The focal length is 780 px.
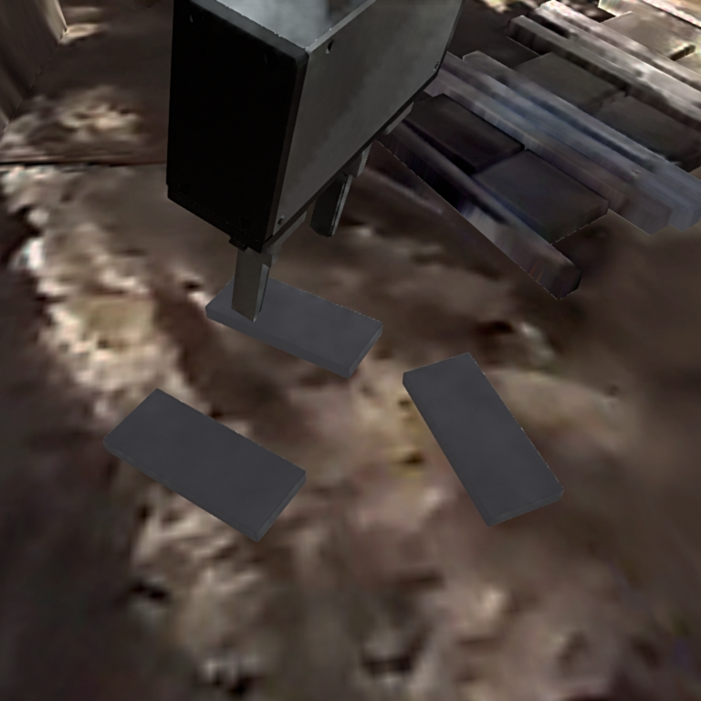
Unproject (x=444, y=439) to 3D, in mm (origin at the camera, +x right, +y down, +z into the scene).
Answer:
(44, 42, 368)

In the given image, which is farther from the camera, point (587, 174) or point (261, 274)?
point (587, 174)

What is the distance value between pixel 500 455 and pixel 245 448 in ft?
0.387

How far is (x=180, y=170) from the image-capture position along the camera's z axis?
27.8 cm

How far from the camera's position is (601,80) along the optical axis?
1.936ft

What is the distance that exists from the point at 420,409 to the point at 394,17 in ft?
0.606

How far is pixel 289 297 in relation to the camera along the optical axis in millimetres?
431

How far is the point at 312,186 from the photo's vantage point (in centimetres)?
29.6

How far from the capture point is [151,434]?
36.8cm

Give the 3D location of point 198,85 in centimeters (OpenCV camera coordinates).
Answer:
(-4.8, -8.3, 24.7)

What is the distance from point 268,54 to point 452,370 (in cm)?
21.0

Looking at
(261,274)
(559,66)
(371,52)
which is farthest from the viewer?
(559,66)

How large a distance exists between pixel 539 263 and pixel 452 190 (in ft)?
0.272

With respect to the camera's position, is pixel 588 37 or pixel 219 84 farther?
pixel 588 37

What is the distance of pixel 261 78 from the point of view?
232 mm

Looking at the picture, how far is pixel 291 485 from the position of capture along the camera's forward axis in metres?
0.350

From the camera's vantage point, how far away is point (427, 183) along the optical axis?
20.33 inches

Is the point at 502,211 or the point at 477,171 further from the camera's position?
the point at 477,171

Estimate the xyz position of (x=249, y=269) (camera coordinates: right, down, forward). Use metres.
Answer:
(-0.045, -0.036, 0.354)

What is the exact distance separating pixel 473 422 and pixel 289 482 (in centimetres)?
9.2

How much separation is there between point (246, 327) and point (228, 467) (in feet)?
0.297

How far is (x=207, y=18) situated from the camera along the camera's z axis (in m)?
0.227

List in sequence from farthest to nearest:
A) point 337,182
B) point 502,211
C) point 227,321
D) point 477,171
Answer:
point 477,171 > point 502,211 > point 227,321 > point 337,182
